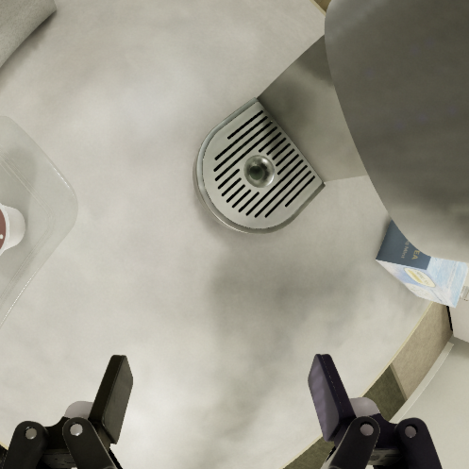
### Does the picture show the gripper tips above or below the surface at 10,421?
above

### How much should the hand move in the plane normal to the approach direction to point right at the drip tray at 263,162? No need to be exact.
right by 1 inch / up by 3 inches

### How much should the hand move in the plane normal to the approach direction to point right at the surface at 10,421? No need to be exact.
left by 10 inches / down by 7 inches

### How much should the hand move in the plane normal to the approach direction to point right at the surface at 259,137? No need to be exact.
right by 1 inch / up by 4 inches

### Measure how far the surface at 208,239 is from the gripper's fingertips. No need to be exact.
around 5 inches

